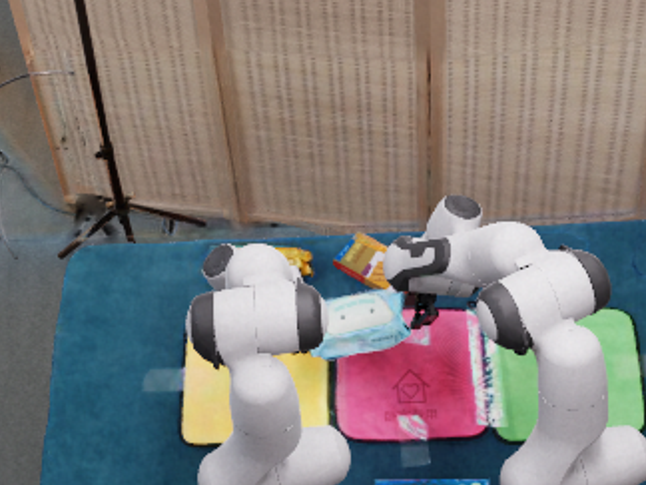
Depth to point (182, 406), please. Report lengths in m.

Approximately 3.36 meters

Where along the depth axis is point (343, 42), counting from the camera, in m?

Approximately 3.77 meters

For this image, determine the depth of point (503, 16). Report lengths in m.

Approximately 3.65 meters

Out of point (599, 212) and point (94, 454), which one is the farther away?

Point (599, 212)

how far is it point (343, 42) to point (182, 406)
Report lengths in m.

Approximately 0.92 meters

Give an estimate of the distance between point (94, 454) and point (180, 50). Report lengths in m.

Approximately 1.10 meters

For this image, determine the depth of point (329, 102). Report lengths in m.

Approximately 3.96 meters

